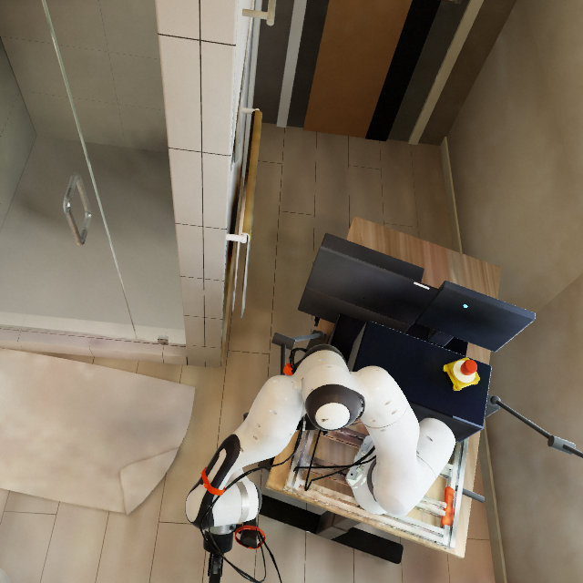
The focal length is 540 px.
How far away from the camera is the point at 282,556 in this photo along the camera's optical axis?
2.154 m

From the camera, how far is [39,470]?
218.3 cm

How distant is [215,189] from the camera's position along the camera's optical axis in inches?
55.24

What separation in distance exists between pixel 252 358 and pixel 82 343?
75.8cm

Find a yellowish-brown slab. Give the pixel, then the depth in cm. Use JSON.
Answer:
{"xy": [253, 157], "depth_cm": 167.9}

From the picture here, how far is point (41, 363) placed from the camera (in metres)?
2.394

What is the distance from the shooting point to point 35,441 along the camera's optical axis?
7.331 feet

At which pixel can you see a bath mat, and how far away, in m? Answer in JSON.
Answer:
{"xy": [119, 443], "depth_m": 2.275}

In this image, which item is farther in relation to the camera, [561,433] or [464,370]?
[561,433]

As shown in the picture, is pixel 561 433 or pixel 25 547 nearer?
pixel 561 433

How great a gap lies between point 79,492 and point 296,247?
153.6cm

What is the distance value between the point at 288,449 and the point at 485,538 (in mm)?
1198

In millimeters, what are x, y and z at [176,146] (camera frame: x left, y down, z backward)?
(271, -342, -1276)

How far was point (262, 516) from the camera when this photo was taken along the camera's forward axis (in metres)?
2.215

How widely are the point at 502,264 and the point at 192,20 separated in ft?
6.185

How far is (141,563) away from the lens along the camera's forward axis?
207.7 centimetres

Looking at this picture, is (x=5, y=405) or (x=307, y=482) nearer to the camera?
(x=307, y=482)

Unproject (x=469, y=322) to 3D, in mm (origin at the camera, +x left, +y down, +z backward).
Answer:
(-523, 92, -1593)

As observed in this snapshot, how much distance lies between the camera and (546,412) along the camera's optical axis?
1999 mm
